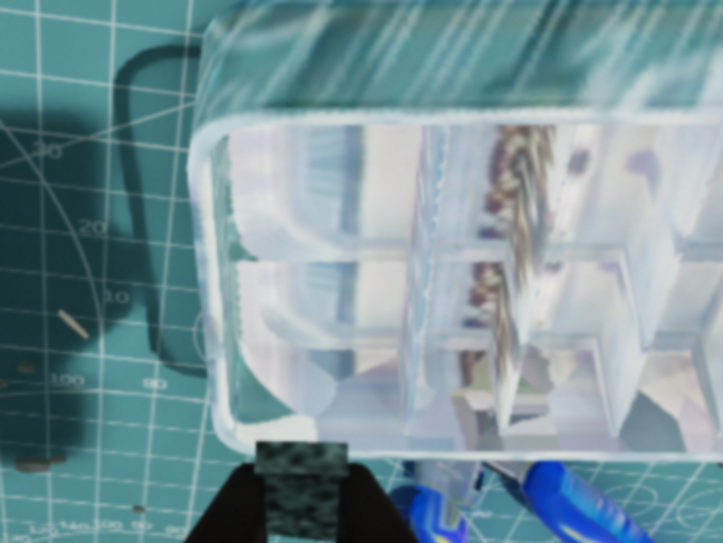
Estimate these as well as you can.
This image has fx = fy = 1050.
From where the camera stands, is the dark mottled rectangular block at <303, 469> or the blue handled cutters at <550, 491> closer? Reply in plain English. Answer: The dark mottled rectangular block, it seems.
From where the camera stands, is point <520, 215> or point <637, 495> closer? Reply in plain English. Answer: Point <520, 215>, it seems.
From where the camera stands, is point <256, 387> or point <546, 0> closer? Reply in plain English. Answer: Point <546, 0>, it seems.
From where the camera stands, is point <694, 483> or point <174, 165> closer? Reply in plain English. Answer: Point <174, 165>, it seems.
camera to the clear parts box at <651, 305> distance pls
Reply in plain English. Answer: About 15.3 cm from the camera.
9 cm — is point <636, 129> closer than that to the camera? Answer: no
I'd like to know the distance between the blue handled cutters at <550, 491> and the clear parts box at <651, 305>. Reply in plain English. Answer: Somewhere around 6.3 cm.
